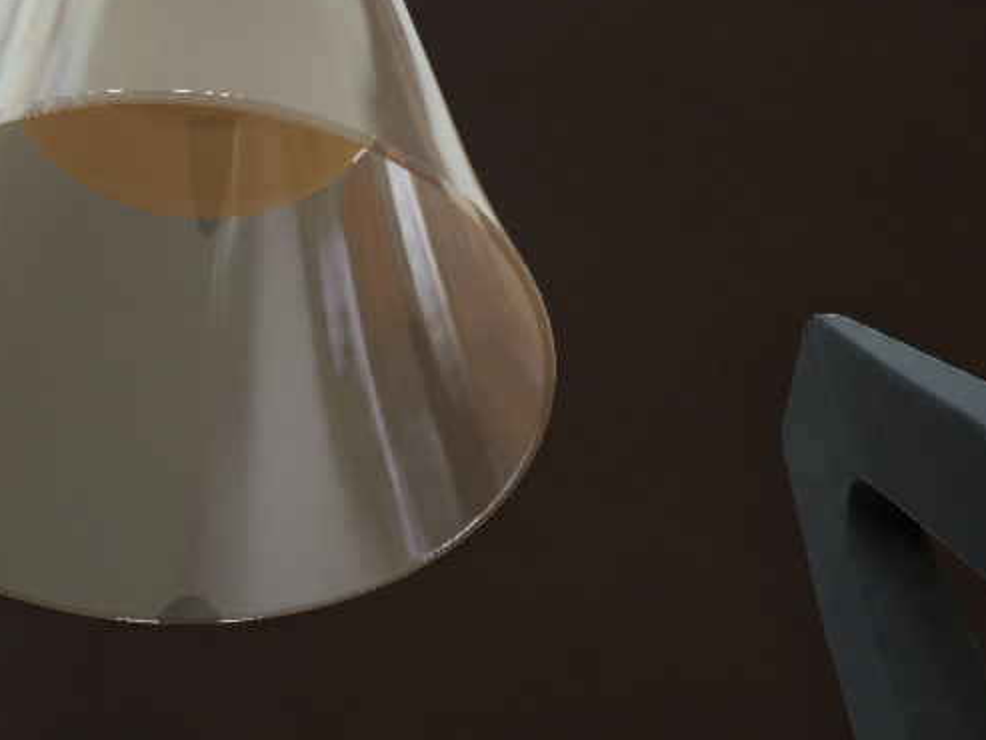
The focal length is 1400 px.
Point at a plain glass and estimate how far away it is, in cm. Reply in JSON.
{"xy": [209, 167], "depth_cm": 20.2}
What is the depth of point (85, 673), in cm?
16.3
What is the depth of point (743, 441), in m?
0.184
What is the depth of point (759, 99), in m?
0.226
